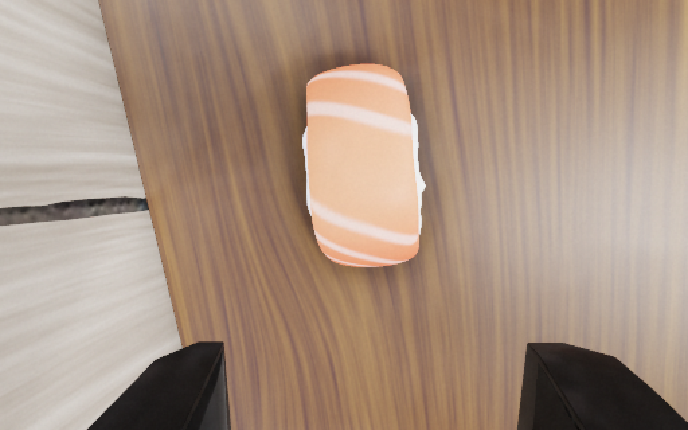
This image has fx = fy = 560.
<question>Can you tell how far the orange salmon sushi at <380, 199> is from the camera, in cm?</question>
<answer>15.1 centimeters</answer>
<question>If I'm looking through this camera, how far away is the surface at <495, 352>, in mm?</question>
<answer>190 millimeters</answer>
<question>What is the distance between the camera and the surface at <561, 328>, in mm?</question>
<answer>185 millimeters</answer>
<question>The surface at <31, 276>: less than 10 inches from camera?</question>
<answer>Yep</answer>
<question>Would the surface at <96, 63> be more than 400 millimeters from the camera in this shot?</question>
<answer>Nope</answer>
